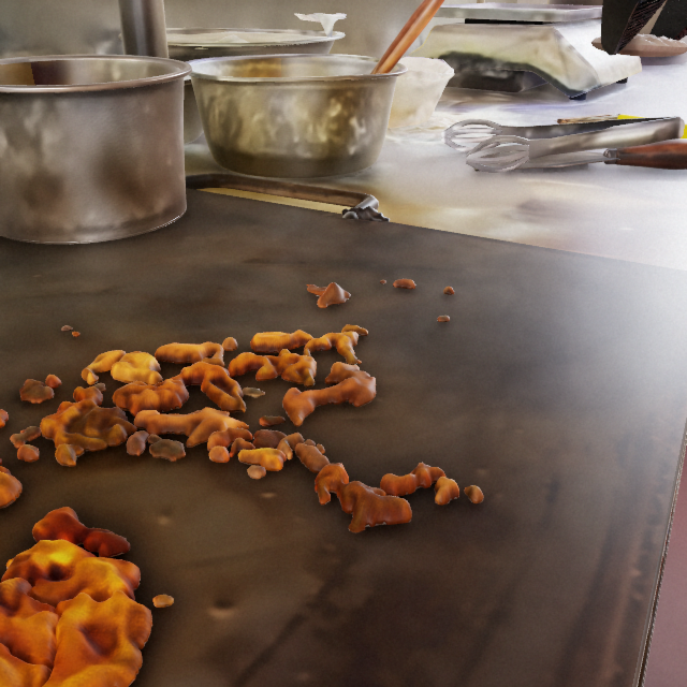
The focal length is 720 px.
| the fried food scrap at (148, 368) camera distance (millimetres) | 299 |
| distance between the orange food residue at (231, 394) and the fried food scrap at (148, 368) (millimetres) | 40 |
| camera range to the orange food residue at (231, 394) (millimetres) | 286 |
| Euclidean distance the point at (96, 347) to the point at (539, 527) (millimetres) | 211 |
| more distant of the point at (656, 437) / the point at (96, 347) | point at (96, 347) |
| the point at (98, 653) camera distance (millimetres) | 174 |
